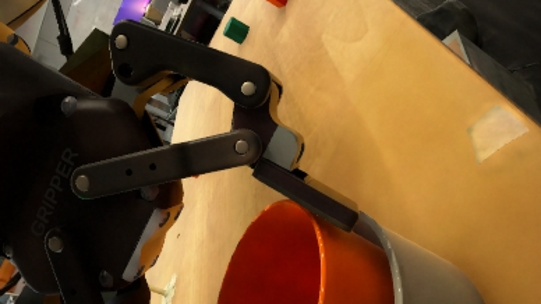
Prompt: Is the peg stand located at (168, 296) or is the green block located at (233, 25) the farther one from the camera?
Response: the green block

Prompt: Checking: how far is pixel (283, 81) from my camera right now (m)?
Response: 0.460 meters

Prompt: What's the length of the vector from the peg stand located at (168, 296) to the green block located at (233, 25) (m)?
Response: 0.482 meters

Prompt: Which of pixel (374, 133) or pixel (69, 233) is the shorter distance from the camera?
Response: pixel (69, 233)

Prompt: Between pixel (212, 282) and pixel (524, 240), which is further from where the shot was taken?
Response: pixel (212, 282)

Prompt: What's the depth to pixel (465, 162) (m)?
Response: 0.192 meters

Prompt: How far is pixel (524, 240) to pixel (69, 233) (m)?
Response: 0.176 meters

